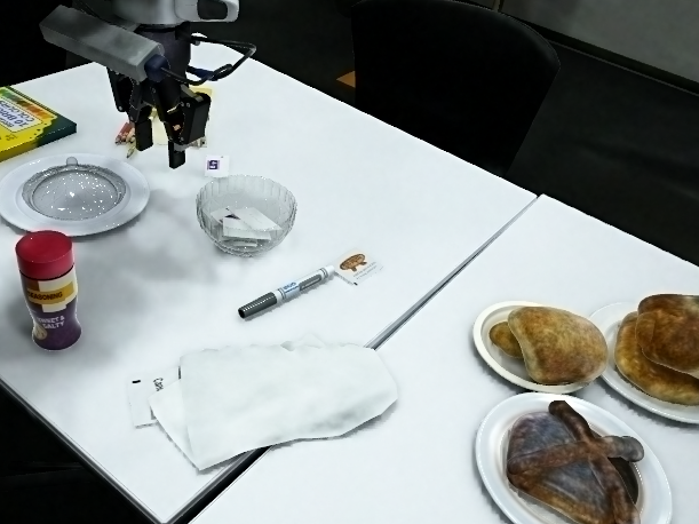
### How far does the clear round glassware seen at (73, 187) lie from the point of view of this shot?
895 mm.

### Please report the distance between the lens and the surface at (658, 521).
660 mm.

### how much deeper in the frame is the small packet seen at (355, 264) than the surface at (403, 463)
222 mm.

